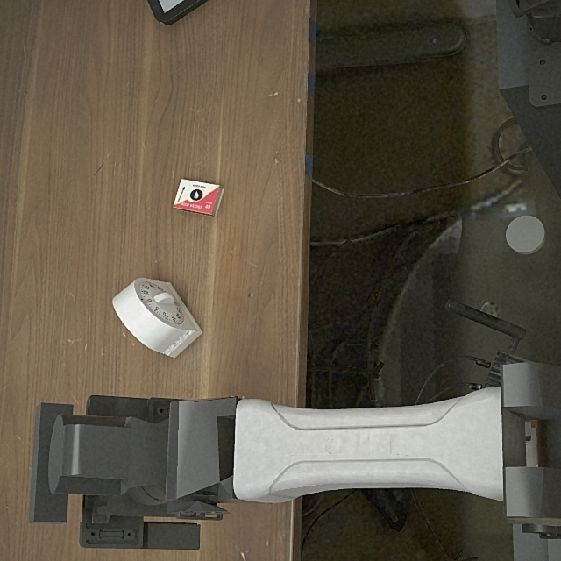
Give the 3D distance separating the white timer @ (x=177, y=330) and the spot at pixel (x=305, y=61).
0.35 meters

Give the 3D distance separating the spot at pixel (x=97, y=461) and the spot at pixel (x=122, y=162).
0.66 meters

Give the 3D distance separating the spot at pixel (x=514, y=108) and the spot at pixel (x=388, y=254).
0.88 meters

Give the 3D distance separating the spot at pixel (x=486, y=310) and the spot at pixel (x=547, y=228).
0.39 meters

